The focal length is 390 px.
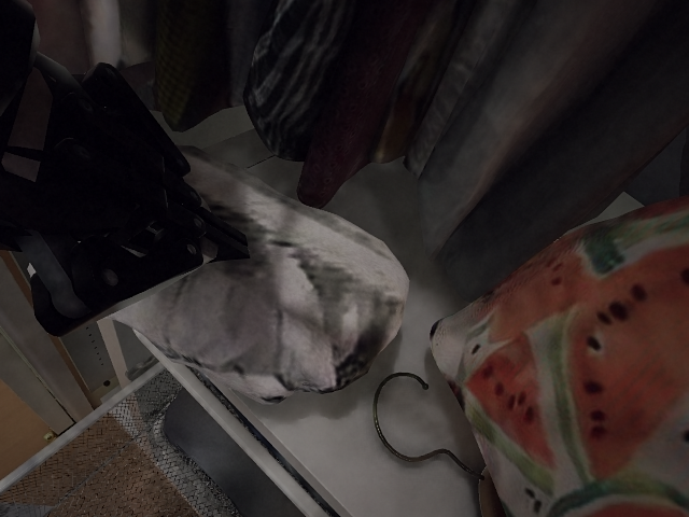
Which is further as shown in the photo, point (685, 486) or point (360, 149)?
point (360, 149)

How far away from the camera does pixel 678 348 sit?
0.13 metres

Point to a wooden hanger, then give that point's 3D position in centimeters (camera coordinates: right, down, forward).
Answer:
(489,492), at (8.5, 13.7, 22.9)

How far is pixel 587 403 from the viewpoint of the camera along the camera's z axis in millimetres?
153

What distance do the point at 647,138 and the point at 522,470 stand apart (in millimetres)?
184

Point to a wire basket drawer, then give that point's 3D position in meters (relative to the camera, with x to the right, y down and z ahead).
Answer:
(66, 437), at (-0.286, 0.184, 0.401)

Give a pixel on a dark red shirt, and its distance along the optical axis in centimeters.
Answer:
(369, 51), 17.6 centimeters

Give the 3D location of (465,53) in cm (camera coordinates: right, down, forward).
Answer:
(6.6, -11.1, 21.2)

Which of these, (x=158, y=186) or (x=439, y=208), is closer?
(x=158, y=186)

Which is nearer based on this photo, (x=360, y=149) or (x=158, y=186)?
(x=158, y=186)

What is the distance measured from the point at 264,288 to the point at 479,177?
145 mm

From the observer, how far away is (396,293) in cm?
23.2

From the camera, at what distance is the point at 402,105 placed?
0.23m

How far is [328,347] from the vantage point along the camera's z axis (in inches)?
8.04

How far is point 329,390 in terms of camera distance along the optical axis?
201mm

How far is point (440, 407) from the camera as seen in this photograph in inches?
10.88

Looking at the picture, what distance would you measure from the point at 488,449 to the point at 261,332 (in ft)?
0.44

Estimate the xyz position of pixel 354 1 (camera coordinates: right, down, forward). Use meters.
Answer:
(0.004, -0.106, 0.161)

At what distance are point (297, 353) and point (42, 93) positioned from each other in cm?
14.6

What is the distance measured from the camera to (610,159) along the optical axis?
0.736 ft
